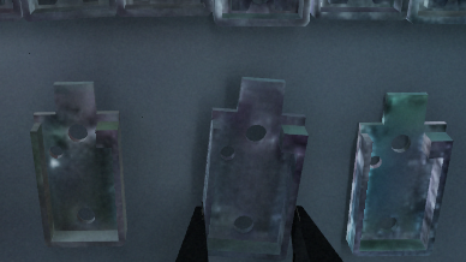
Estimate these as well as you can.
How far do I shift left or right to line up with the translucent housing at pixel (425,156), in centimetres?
4.1 centimetres to the right
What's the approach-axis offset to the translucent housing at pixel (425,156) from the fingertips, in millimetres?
About 11 millimetres
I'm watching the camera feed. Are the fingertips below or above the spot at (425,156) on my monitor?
Below
